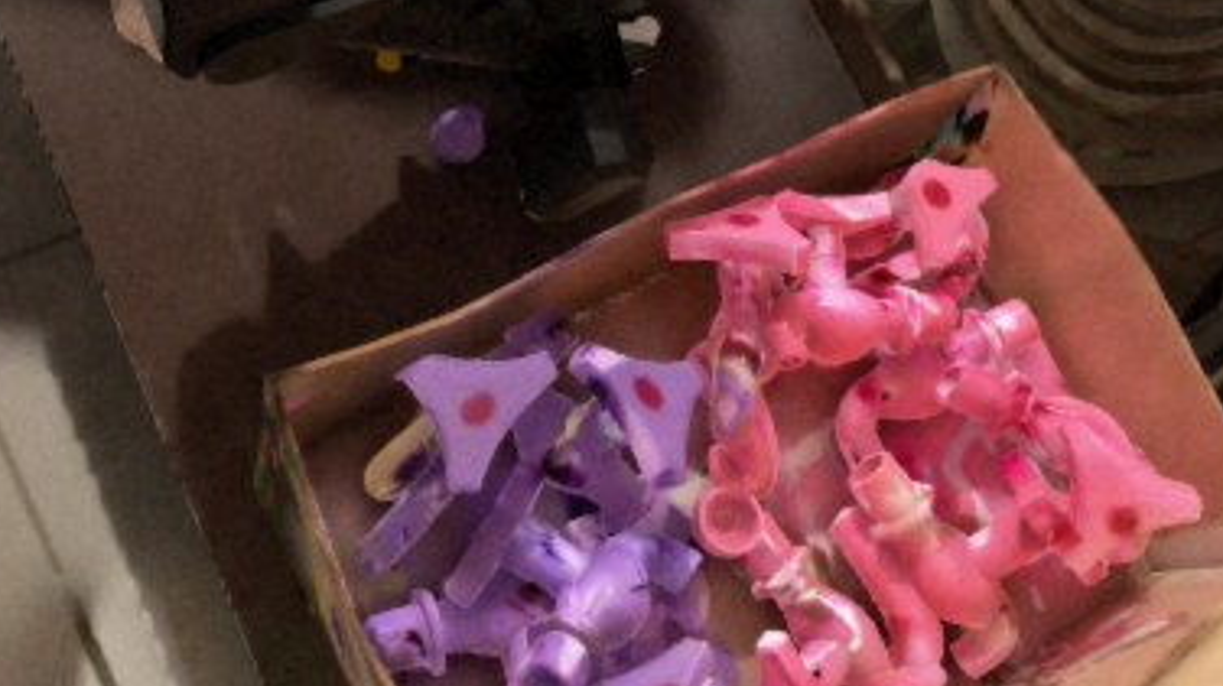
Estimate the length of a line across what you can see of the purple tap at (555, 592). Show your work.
Actual span ≈ 5.8 cm
Endpoints: (472, 543), (631, 637)
Apparent span = √((631 − 472)² + (637 − 543)²) = 185 px
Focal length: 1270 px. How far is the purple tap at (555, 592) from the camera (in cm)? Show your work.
Depth = focal length × actual span ÷ apparent span = 1270 × 5.8 ÷ 185 = 39.8 cm
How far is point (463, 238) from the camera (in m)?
0.588
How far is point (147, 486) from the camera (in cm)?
63.2
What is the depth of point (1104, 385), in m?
0.516
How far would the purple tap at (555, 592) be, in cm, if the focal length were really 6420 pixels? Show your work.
Depth = focal length × actual span ÷ apparent span = 6420 × 5.8 ÷ 185 = 201.3 cm
